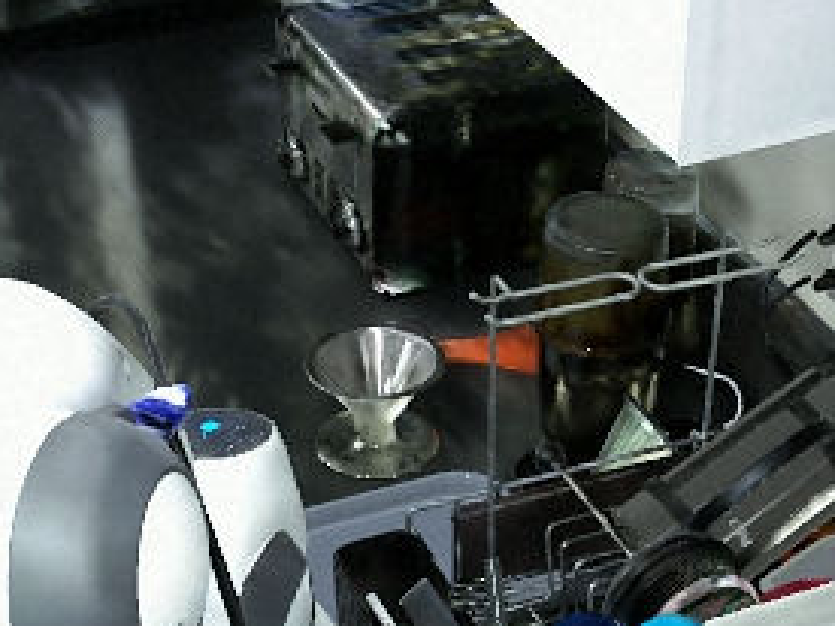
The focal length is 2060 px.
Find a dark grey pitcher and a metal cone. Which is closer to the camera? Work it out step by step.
Dark grey pitcher: at (739, 482), depth ≈ 134.1 cm
Metal cone: at (391, 443), depth ≈ 170.8 cm
Compare the depths: 134.1 < 170.8
Closer to the camera: dark grey pitcher
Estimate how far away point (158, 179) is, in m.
2.05
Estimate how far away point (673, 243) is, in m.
1.77
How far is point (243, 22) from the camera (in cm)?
235.3
